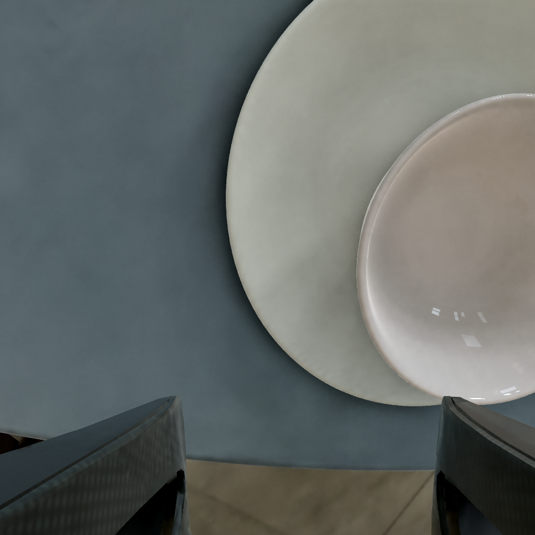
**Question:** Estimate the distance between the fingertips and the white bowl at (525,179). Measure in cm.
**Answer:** 20.2 cm.

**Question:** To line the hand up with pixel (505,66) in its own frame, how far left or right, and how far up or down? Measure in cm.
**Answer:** Right: 8.1 cm, then up: 4.5 cm.

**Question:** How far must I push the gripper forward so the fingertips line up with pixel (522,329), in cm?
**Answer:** 16.4 cm.

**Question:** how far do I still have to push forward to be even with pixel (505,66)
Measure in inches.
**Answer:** 7.9 in.

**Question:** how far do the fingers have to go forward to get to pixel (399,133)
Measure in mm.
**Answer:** 189 mm.

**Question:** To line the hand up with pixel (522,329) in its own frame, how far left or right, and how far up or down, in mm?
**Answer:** Right: 89 mm, then down: 55 mm.

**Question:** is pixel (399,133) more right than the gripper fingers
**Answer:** Yes.

